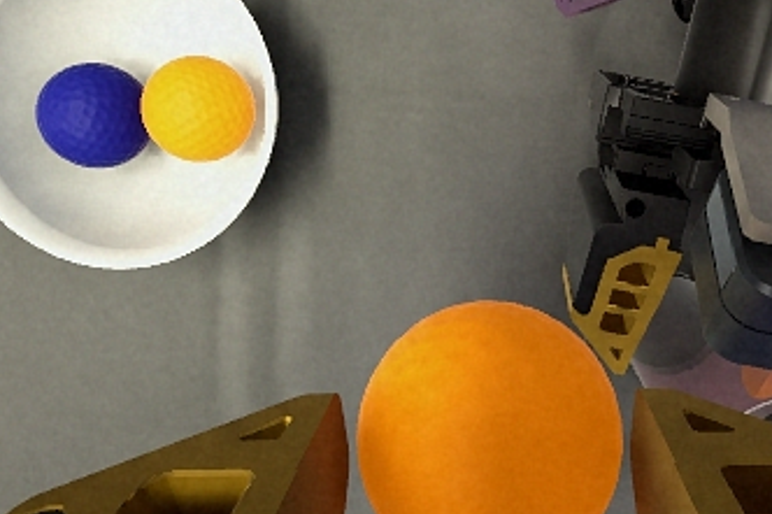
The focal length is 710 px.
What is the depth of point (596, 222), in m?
0.209
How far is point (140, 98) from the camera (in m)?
0.256
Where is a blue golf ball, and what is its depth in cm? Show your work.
Location: (105, 101)
Edges: (93, 63), (93, 166)
Size in pixels = 166 - 63 = 103 px
True size: about 3.7 cm
Distance = focal length * true size / size in pixels = 710 * 3.7 / 103 = 25.5 cm
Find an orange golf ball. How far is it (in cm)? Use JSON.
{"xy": [468, 396], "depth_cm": 8.8}
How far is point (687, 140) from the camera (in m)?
0.199
